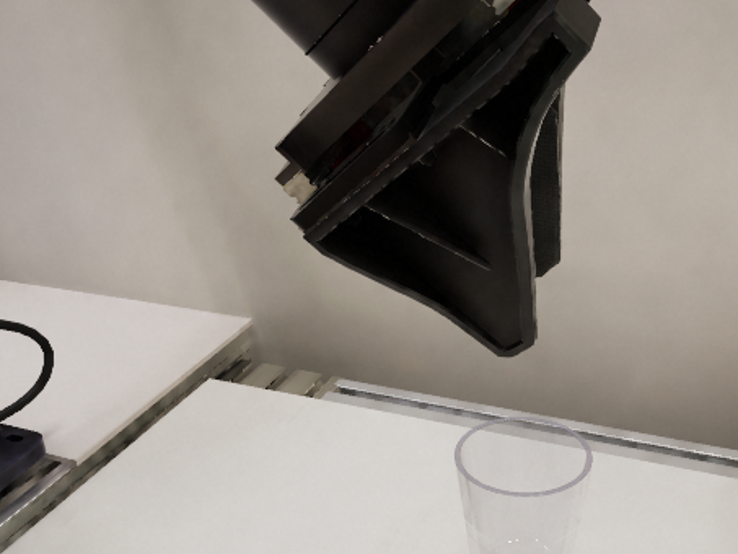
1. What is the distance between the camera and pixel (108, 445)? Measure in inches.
~23.7 in
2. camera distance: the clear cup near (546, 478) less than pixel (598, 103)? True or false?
true
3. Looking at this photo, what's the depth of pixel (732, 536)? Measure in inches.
~19.0 in
